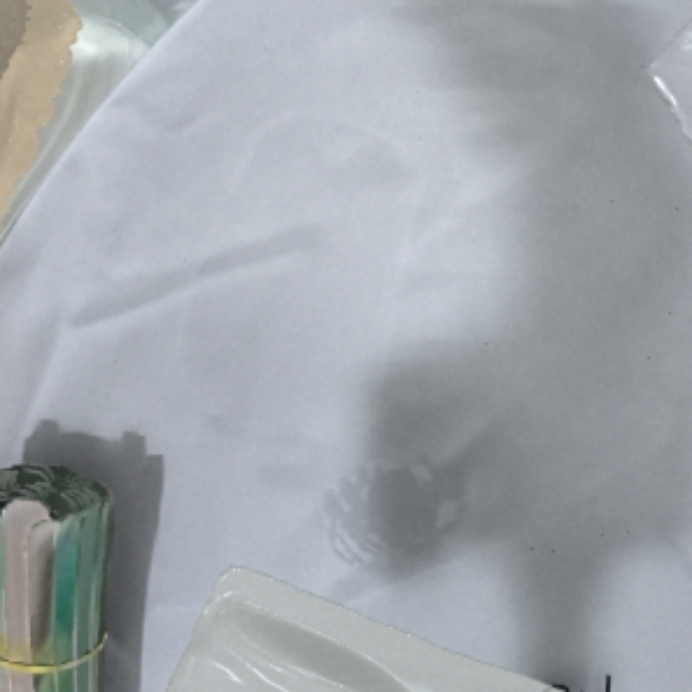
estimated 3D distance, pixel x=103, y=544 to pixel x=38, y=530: 28 millimetres
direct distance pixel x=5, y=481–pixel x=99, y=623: 55 millimetres
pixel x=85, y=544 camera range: 152 millimetres
